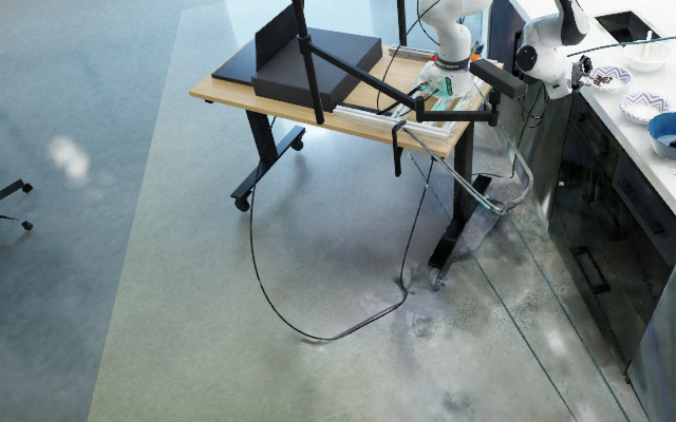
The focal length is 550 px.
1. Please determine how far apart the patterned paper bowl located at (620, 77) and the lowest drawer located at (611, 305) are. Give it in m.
0.80 meters
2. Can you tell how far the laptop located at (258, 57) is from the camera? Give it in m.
2.24 meters
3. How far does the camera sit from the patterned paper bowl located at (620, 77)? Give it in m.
1.86 meters
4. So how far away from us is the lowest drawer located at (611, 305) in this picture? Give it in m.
1.98 meters
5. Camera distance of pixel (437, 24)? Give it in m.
1.83 meters
